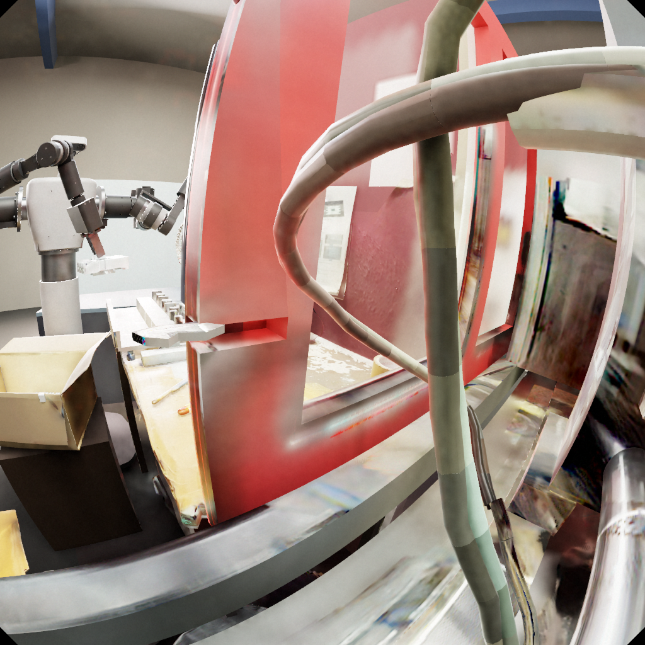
The dark box at [79, 513] is farther from the camera than the spot at pixel [221, 264] by 450 mm.
Of the spot at pixel [346, 320] and the plastic cover at [89, 267], the shallower in depth is the spot at pixel [346, 320].
In this image, the depth of the light grey block at [152, 360] is roughly 555 mm.
The picture puts the spot at pixel [218, 257] at a depth of 173 mm.
When the spot at pixel [603, 390] and the spot at pixel [180, 601] are compared by camera distance, the farther is the spot at pixel [603, 390].
The spot at pixel [447, 354] is at a depth of 82 mm.
